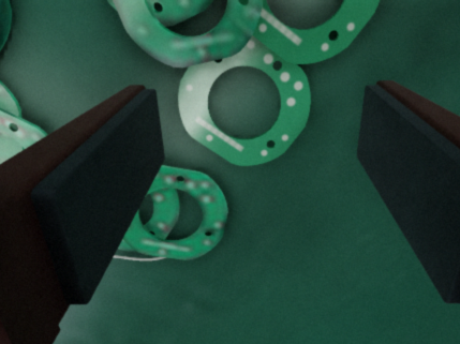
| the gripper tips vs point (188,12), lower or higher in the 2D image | lower |
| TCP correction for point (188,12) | left by 2.2cm / up by 2.5cm |
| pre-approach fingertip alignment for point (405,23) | right by 4.5cm / up by 2.2cm |
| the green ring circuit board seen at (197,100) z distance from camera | 13.1cm |
